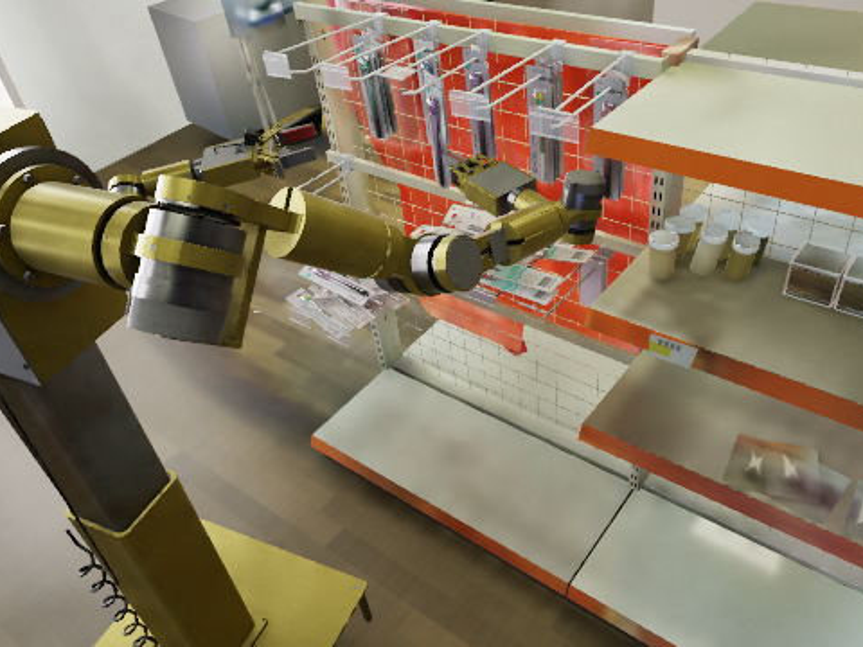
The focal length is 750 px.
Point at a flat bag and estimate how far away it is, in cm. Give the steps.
Location: (788, 468)
Edges: (766, 471), (819, 471)
Apparent size = 819 - 766 = 53 px
Actual size ≈ 9.3 cm
Distance = focal length · actual size / apparent size = 750 · 9.3 / 53 = 131.6 cm
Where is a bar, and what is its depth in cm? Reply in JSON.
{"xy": [328, 15], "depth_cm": 164.2}
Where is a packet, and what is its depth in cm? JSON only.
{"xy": [338, 302], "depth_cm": 189.1}
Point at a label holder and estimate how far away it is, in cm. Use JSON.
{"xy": [565, 128], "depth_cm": 109.4}
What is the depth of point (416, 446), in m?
2.183
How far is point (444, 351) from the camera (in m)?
2.489
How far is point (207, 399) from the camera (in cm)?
262.1
